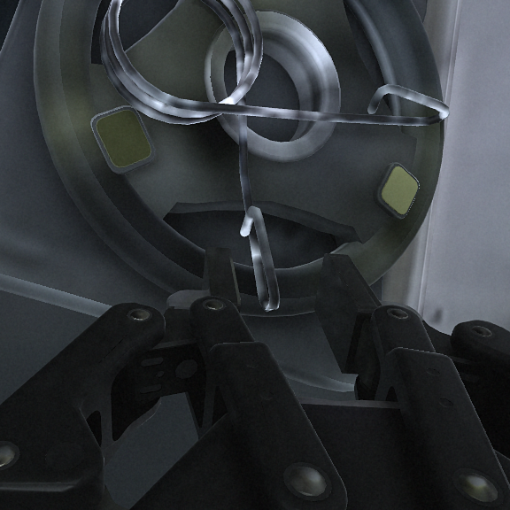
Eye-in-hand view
Q: Is the spot at (215, 98) positioned to the left or right of the gripper in this frame?
[A] left
[B] right
A: [A] left
Q: Estimate the straight-line distance from the gripper tips to the silver spring barbell clip located at (250, 71).
[A] 8.5 cm
[B] 2.7 cm
[C] 4.7 cm
A: [A] 8.5 cm
Q: Does the spot at (384, 243) lie closer than 4.6 cm to the tips of the claw?
[A] No
[B] Yes
A: [A] No
Q: What's the along-axis gap between the gripper tips and the spot at (215, 98)?
[A] 15.4 cm
[B] 33.3 cm
[C] 3.3 cm
[D] 7.1 cm
A: [D] 7.1 cm
Q: From where the fingers are now, what move reaches the spot at (306, 356)? Give all three directions.
[A] left by 2.9 cm, then up by 7.0 cm, then forward by 5.0 cm
[B] right by 2.9 cm, then down by 7.0 cm, then forward by 5.0 cm
[C] left by 2.9 cm, then down by 7.0 cm, then forward by 5.0 cm
[D] right by 2.9 cm, then up by 7.0 cm, then forward by 5.0 cm
A: [B] right by 2.9 cm, then down by 7.0 cm, then forward by 5.0 cm
